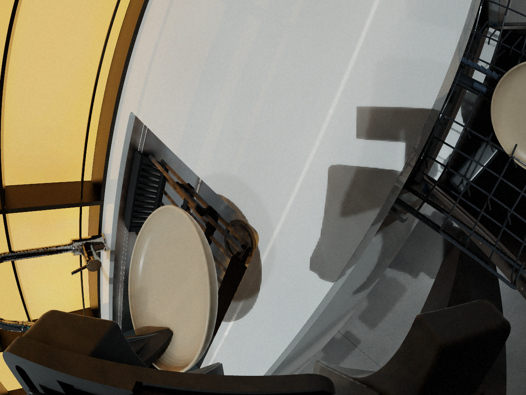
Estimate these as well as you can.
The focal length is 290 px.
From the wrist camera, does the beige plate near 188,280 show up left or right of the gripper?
left
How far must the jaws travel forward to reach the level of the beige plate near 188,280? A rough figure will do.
approximately 15 centimetres
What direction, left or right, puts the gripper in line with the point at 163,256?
left
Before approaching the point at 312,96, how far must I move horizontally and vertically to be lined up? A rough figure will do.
4 centimetres right and 15 centimetres up
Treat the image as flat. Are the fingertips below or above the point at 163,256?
below
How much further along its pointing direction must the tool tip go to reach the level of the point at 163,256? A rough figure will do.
approximately 20 centimetres
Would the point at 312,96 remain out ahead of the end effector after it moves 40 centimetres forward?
no
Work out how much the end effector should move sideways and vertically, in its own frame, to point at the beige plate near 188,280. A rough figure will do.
8 centimetres left and 4 centimetres down
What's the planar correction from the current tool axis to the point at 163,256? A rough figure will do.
13 centimetres left and 4 centimetres down
